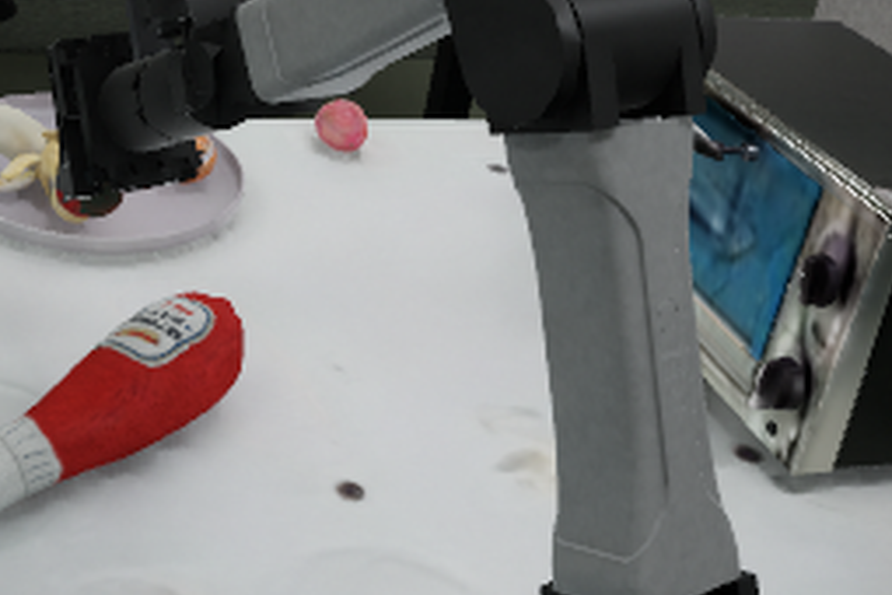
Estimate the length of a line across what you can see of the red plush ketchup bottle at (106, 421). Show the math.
Physical size ≈ 6.4 cm
Edge pixels: (71, 368), (129, 454)
Apparent size = √((129 − 71)² + (454 − 368)²) = 104 px
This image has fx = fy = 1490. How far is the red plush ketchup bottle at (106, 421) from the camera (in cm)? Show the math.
Distance from the camera = focal length × physical size / apparent size = 1490 × 6.4 / 104 = 91.7 cm
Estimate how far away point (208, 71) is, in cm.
80.3
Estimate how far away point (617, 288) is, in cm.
59.3
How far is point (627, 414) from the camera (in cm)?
59.4
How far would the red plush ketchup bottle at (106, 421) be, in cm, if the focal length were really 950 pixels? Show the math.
Distance from the camera = focal length × physical size / apparent size = 950 × 6.4 / 104 = 58.5 cm
